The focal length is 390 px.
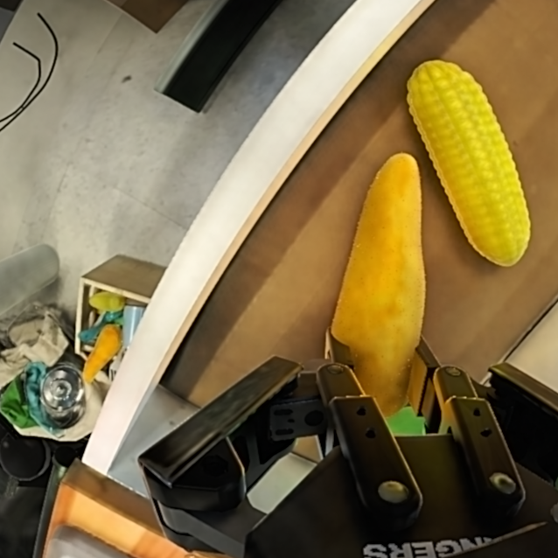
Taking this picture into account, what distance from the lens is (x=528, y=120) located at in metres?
0.15

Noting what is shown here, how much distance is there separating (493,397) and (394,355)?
40mm

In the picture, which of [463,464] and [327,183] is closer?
[463,464]

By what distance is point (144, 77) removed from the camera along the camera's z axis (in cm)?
58.9

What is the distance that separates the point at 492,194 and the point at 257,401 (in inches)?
4.48

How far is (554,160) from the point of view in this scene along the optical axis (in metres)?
0.15

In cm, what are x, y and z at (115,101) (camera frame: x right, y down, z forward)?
(-28.1, -32.1, 60.3)

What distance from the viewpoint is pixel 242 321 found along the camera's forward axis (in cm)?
18.5

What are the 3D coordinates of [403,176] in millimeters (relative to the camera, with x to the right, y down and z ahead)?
(44, -39, 136)

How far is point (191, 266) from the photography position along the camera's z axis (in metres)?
0.10

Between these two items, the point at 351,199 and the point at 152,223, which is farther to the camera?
the point at 152,223

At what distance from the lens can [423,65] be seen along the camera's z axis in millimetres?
131

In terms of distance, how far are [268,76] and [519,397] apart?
60.8cm

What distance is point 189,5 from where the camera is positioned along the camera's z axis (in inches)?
21.61

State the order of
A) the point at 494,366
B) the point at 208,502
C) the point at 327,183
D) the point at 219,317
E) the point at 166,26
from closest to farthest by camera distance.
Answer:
1. the point at 208,502
2. the point at 494,366
3. the point at 327,183
4. the point at 219,317
5. the point at 166,26

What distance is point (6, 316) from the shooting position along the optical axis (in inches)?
29.02

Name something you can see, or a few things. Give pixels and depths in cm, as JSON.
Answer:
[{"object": "yellow corn", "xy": [448, 108], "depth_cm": 12.6}]

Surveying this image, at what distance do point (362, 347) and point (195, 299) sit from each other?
2.62 inches
